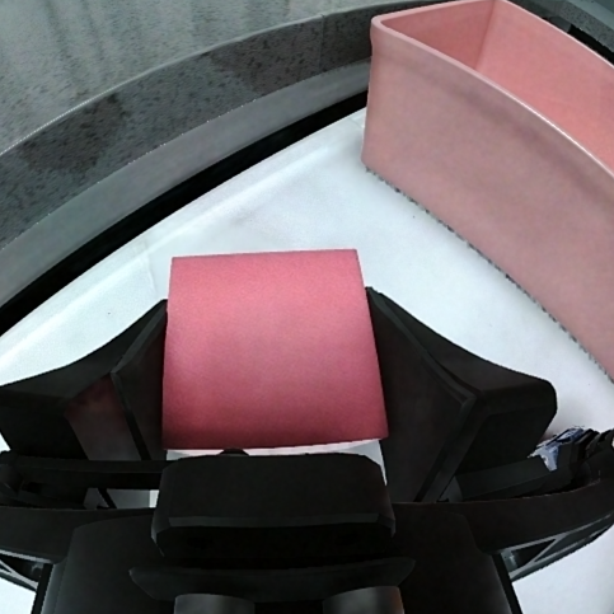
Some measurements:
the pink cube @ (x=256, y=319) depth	10 cm.
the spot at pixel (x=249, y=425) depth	9 cm.
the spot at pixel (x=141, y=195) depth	19 cm.
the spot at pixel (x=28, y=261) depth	16 cm.
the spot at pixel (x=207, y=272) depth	11 cm.
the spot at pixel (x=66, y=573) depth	3 cm.
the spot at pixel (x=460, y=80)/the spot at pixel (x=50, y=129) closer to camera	The spot at pixel (x=50, y=129).
